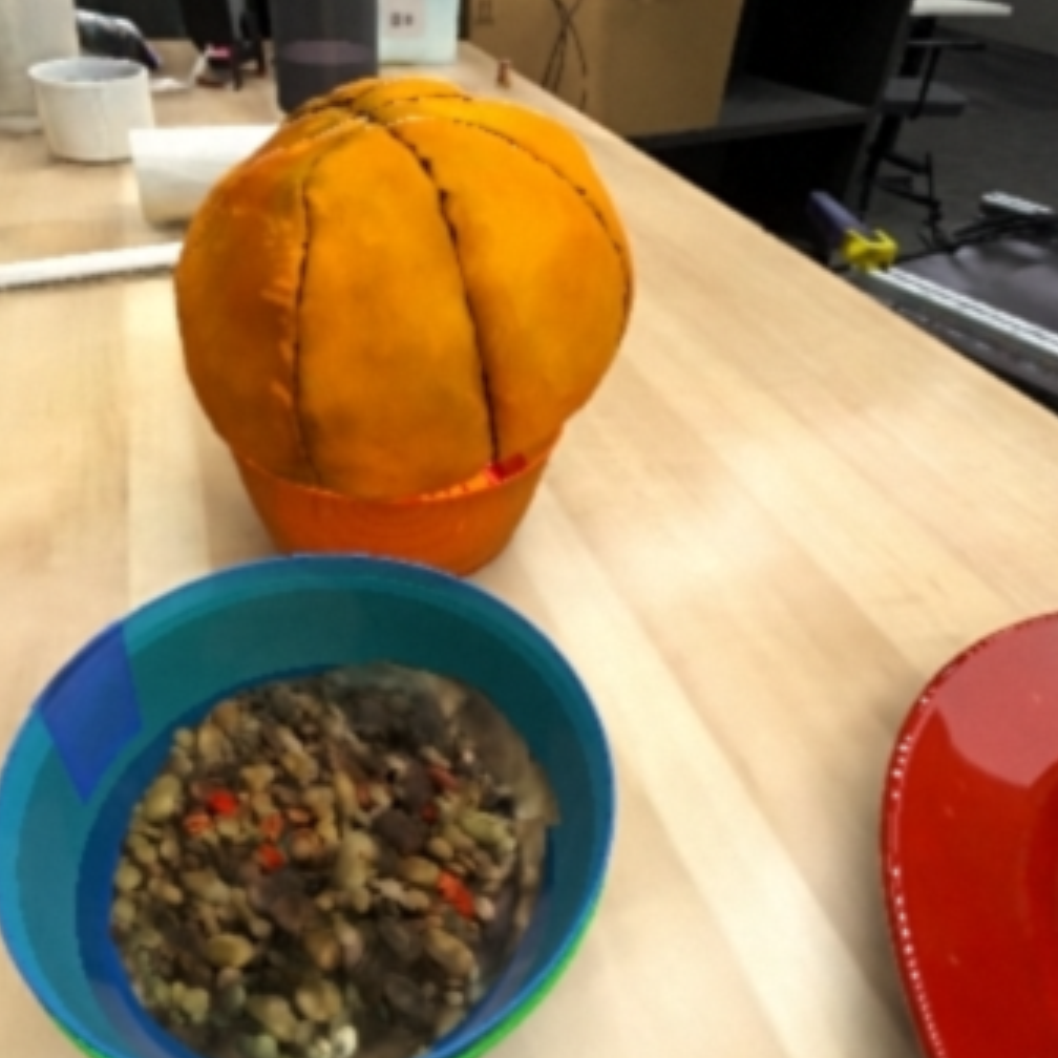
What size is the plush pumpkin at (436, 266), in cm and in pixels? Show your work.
Physical size ≈ 12.6 cm
Endpoints: (192, 389), (604, 183)
Apparent size = √((604 - 192)² + (389 - 183)²) = 461 px
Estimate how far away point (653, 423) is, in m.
0.377
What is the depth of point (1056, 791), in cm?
22.0
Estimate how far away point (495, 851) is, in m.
0.182
